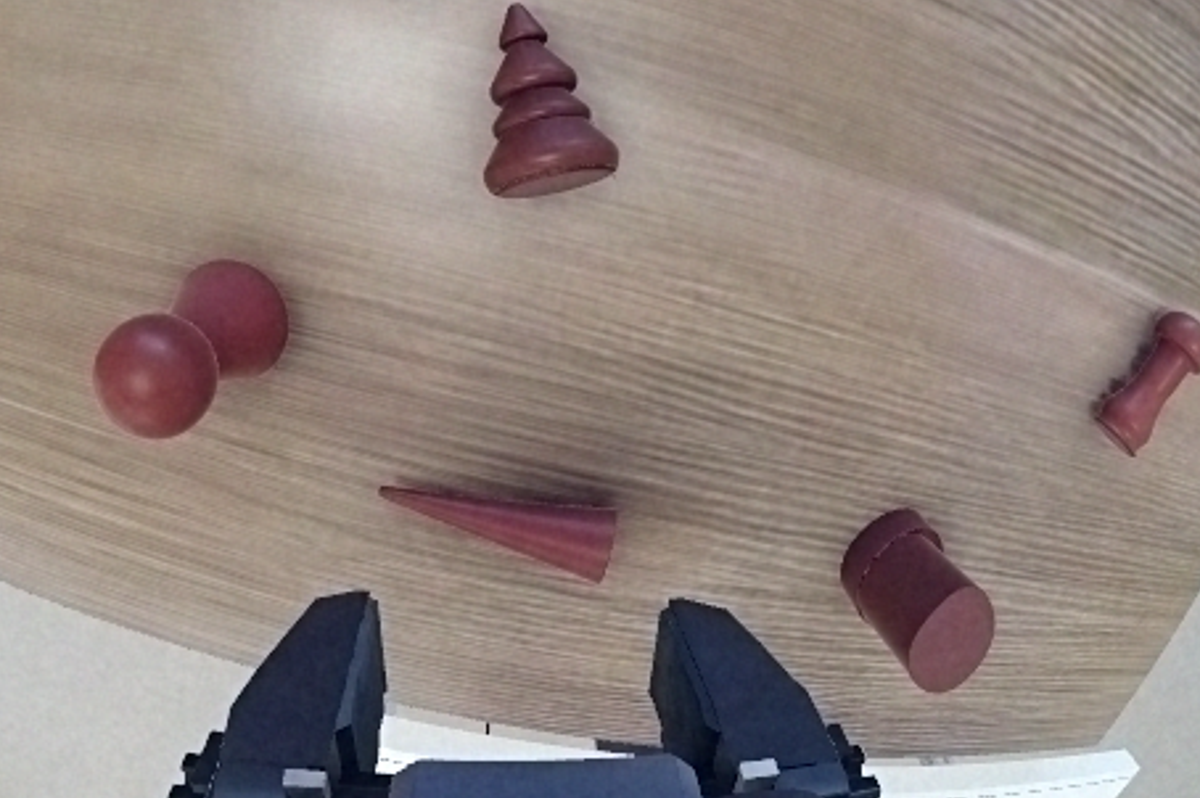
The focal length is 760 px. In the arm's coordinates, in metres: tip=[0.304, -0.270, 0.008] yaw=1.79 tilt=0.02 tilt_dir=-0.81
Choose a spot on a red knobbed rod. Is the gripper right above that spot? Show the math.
Red knobbed rod: at (1122, 408)
Where the gripper would land: (518, 415)
Error right in the image ≈ 0.223 m
Error up in the image ≈ 0.004 m
Image right, in the arm's axes = (cos(yaw), sin(yaw)) = (cos(1.79), sin(1.79)) = (-0.217, 0.976)
Image up, in the arm's axes = (-sin(yaw), cos(yaw)) = (-0.976, -0.217)
Move = error right · image right + error up · image up = 0.223 · (-0.217, 0.976) + 0.004 · (-0.976, -0.217) = (-0.052, 0.217) m
New position = tip + move = (0.304, -0.270) + (-0.052, 0.217) = (0.252, -0.053) m
Length of the move = √((-0.052)² + 0.217²) = 0.223 m
Lined up (within 0.02 m)? 0.223 ≥ 0.02, so no
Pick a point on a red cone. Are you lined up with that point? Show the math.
Red cone: at (524, 524)
Where the gripper would land: (518, 415)
Error right in the image ≈ 0.002 m
Error up in the image ≈ -0.030 m
Image right, in the arm's axes = (cos(yaw), sin(yaw)) = (cos(1.79), sin(1.79)) = (-0.217, 0.976)
Image up, in the arm's axes = (-sin(yaw), cos(yaw)) = (-0.976, -0.217)
Move = error right · image right + error up · image up = 0.002 · (-0.217, 0.976) + (-0.030) · (-0.976, -0.217) = (0.029, 0.008) m
New position = tip + move = (0.304, -0.270) + (0.029, 0.008) = (0.333, -0.262) m
Length of the move = √(0.029² + 0.008²) = 0.030 m
Lined up (within 0.02 m)? 0.030 ≥ 0.02, so no
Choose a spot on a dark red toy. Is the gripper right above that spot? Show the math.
Dark red toy: at (545, 104)
Where the gripper would land: (518, 415)
Error right in the image ≈ 0.006 m
Error up in the image ≈ 0.093 m
Image right, in the arm's axes = (cos(yaw), sin(yaw)) = (cos(1.79), sin(1.79)) = (-0.217, 0.976)
Image up, in the arm's axes = (-sin(yaw), cos(yaw)) = (-0.976, -0.217)
Move = error right · image right + error up · image up = 0.006 · (-0.217, 0.976) + 0.093 · (-0.976, -0.217) = (-0.092, -0.014) m
New position = tip + move = (0.304, -0.270) + (-0.092, -0.014) = (0.212, -0.284) m
Length of the move = √((-0.092)² + (-0.014)²) = 0.093 m
Lined up (within 0.02 m)? 0.093 ≥ 0.02, so no
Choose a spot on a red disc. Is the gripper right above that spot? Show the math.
Red disc: at (881, 535)
Where the gripper would land: (518, 415)
Error right in the image ≈ 0.127 m
Error up in the image ≈ -0.044 m
Image right, in the arm's axes = (cos(yaw), sin(yaw)) = (cos(1.79), sin(1.79)) = (-0.217, 0.976)
Image up, in the arm's axes = (-sin(yaw), cos(yaw)) = (-0.976, -0.217)
Move = error right · image right + error up · image up = 0.127 · (-0.217, 0.976) + (-0.044) · (-0.976, -0.217) = (0.015, 0.133) m
New position = tip + move = (0.304, -0.270) + (0.015, 0.133) = (0.319, -0.137) m
Length of the move = √(0.015² + 0.133²) = 0.134 m
Lined up (within 0.02 m)? 0.134 ≥ 0.02, so no
